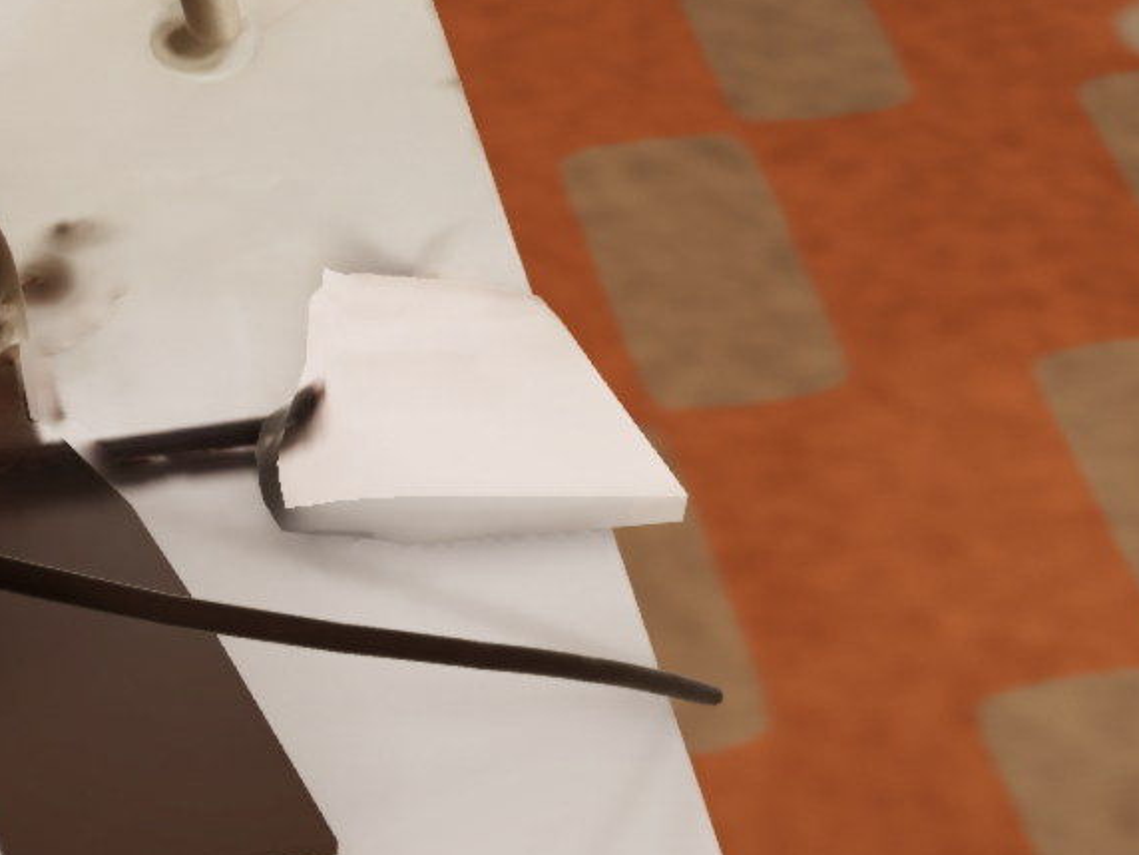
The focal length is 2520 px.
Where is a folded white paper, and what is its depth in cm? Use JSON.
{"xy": [526, 433], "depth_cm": 49.6}
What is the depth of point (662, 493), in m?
0.504
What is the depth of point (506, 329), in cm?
50.0
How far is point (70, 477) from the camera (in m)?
0.503
